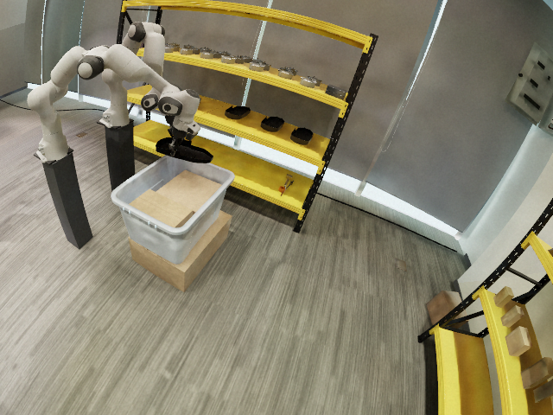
**Question:** I'd like to know which is nearer the camera: the spot at pixel column 111, row 56 or the cardboard box at column 174, row 277.
**Answer:** spot at pixel column 111, row 56

**Question:** i need the depth for the plastic box at column 177, row 250
Give it in m. Round it. Leave out the unit.
**Answer:** 1.1

**Question:** Of the two, the spot at pixel column 168, row 160 and the spot at pixel column 318, row 140, which is closest to the camera?
**Answer:** spot at pixel column 168, row 160

**Question:** What's the range from the camera to the spot at pixel column 70, row 238 (m)? Round it. Leave out the unit.
**Answer:** 1.2

**Question:** Compute the norm of the vector from the plastic box at column 177, row 250 to the spot at pixel column 111, row 56. Give it in m. Round it. Leave out the unit.
**Answer:** 0.9

**Question:** I'd like to know the distance between the spot at pixel column 542, row 248 and the cardboard box at column 174, row 277. Give it in m. Round it. Leave out the unit.
**Answer:** 1.9

**Question:** Which one is more in the foreground, the spot at pixel column 216, row 232 or the spot at pixel column 173, row 209?
**Answer:** spot at pixel column 173, row 209

